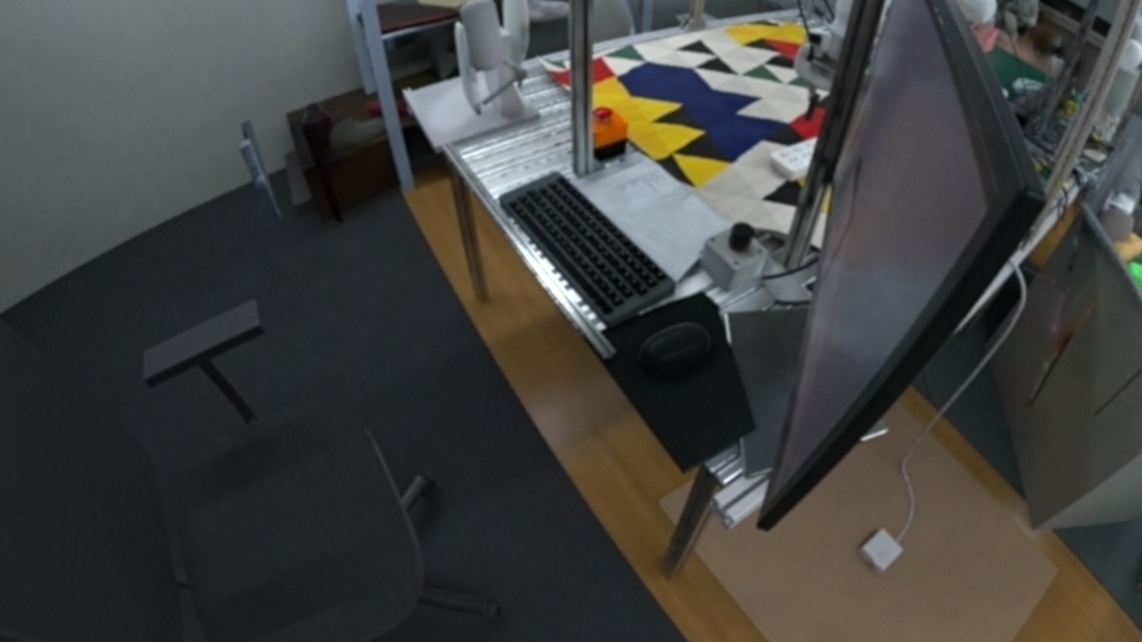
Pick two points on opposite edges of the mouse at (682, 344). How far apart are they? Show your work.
True size ≈ 10.3 cm
Edge pixels: (639, 366), (707, 332)
Apparent size = √((707 − 639)² + (366 − 332)²) = 76 px
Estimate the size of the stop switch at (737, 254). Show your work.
True size ≈ 9.6 cm
Edge pixels: (706, 272), (759, 242)
Apparent size = √((759 − 706)² + (272 − 242)²) = 61 px
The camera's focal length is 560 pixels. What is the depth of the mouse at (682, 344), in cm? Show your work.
Depth = focal length × true size / apparent size = 560 × 10.3 / 76 = 75.9 cm
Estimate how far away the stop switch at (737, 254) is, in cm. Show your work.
Depth = focal length × true size / apparent size = 560 × 9.6 / 61 = 88.1 cm
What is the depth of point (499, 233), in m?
2.016
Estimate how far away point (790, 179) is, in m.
1.071
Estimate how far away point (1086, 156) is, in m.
1.443
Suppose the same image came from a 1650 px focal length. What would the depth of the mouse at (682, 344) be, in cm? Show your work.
Depth = focal length × true size / apparent size = 1650 × 10.3 / 76 = 223.6 cm
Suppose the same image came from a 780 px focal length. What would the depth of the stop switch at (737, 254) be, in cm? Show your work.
Depth = focal length × true size / apparent size = 780 × 9.6 / 61 = 122.8 cm
